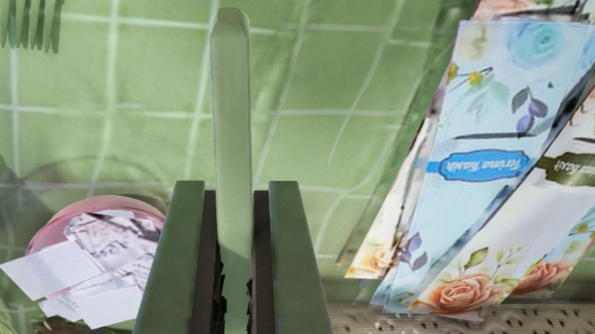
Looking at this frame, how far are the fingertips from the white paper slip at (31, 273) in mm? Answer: 292 mm
